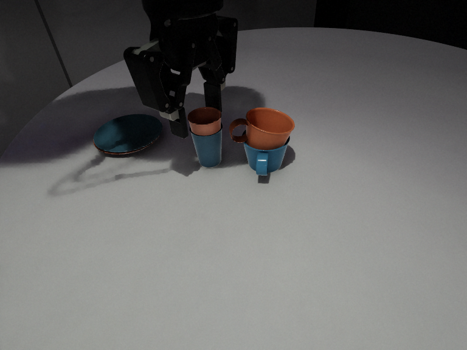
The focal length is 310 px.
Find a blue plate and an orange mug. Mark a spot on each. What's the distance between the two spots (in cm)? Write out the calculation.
Blue plate: pixel (144, 129), depth ≈ 47.0 cm
Orange mug: pixel (267, 136), depth ≈ 34.7 cm
Offset across the image ≈ 17.5 cm
Depth offset = 47.0 − 34.7 = 12.3 cm
Total distance = √(offset across the image² + depth offset²) = √(17.5² + 12.3²) = 21.4 cm
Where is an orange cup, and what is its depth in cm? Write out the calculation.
Pixel: (210, 121)
Edge pixels: (189, 121), (220, 121)
Size in the image = 220 − 189 = 31 px
Actual size ≈ 3.7 cm
Depth = focal length × actual size / size in the image = 310 × 3.7 / 31 = 37.0 cm
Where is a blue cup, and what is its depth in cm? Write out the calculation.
Pixel: (213, 155)
Edge pixels: (195, 147), (221, 144)
Size in the image = √((221 − 195)² + (147 − 144)²) = 26 px
Actual size ≈ 3.3 cm
Depth = focal length × actual size / size in the image = 310 × 3.3 / 26 = 39.3 cm
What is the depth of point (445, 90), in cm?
53.1
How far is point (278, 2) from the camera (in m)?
1.149
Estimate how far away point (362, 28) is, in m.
1.314
